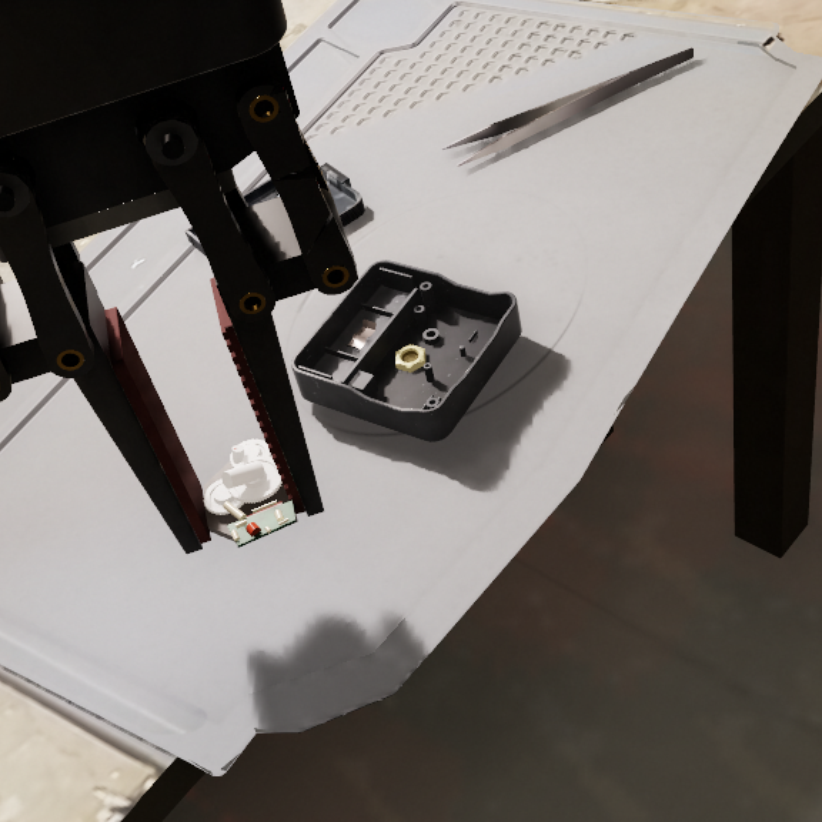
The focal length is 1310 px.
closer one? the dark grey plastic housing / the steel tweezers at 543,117 The dark grey plastic housing
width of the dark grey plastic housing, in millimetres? 59 millimetres
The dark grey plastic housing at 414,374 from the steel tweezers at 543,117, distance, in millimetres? 136 millimetres
